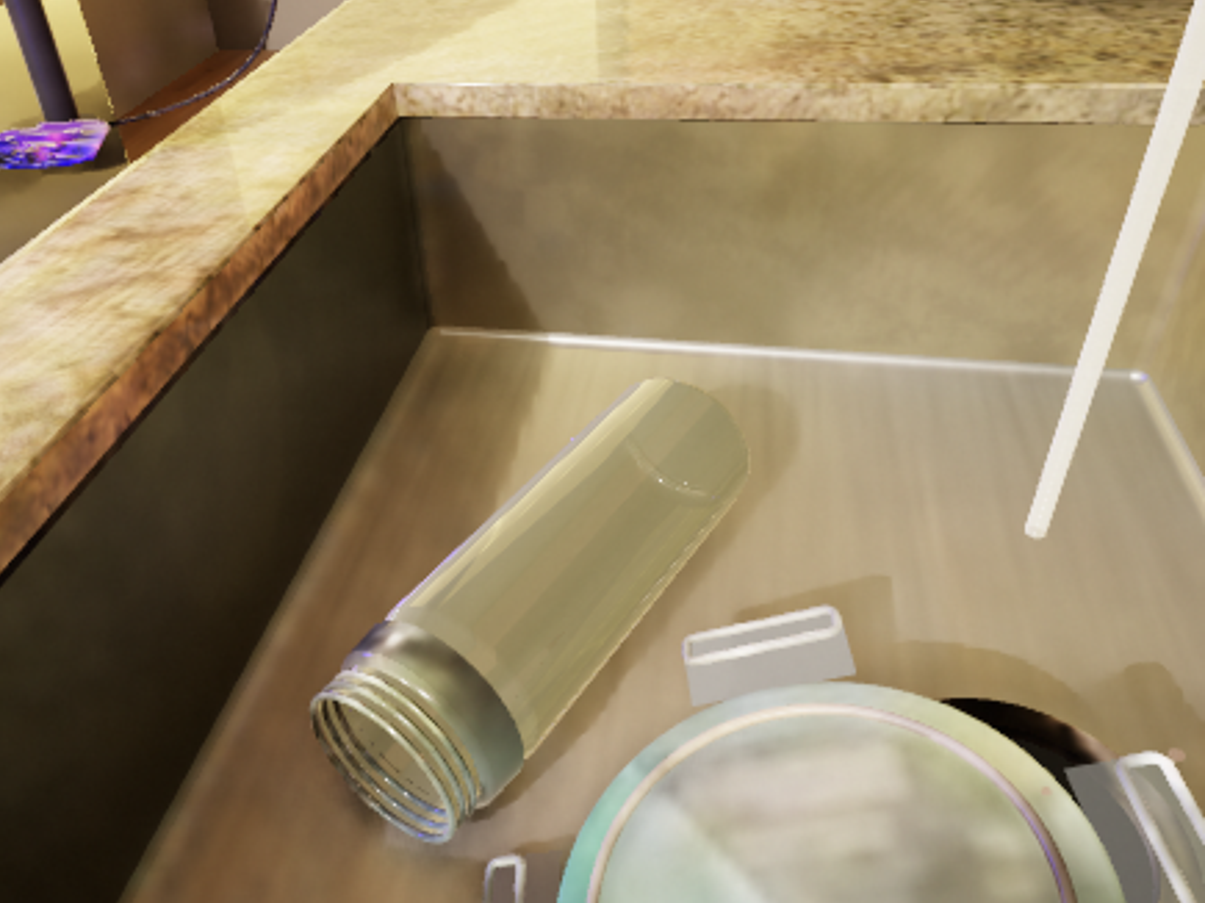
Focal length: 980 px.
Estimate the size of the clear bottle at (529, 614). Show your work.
True span ~ 20.7 cm
Opposite edges: (354, 790), (730, 414)
Span in the image = sqrt((730 - 354)**2 + (790 - 414)**2) = 532 px
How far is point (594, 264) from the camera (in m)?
0.54
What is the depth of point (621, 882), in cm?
29.6
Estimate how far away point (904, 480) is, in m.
0.46
